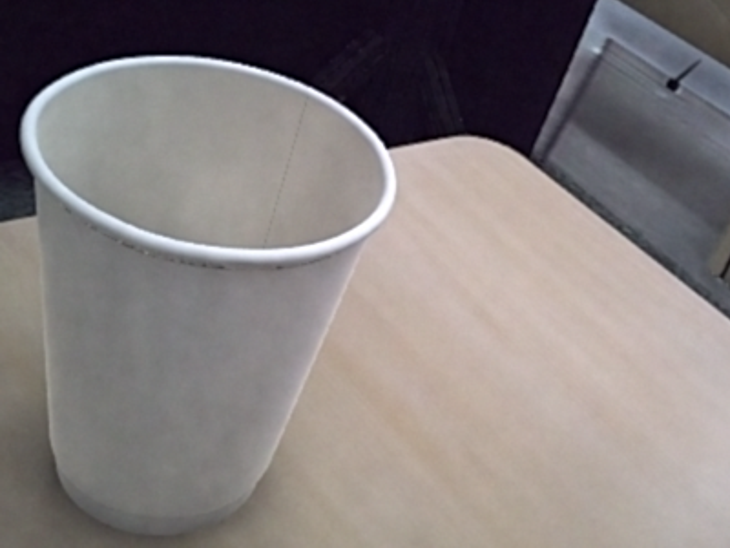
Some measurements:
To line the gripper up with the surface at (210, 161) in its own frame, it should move 2.9 inches left and 2.4 inches down.
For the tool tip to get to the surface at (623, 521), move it 2.1 inches right, 7.2 inches down and 6.7 inches forward.
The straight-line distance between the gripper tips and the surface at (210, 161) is 8.3 inches.
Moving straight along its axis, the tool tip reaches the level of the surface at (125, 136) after 7.0 inches.
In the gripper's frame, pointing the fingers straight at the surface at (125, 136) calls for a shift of 3.6 inches left and 1.8 inches down.
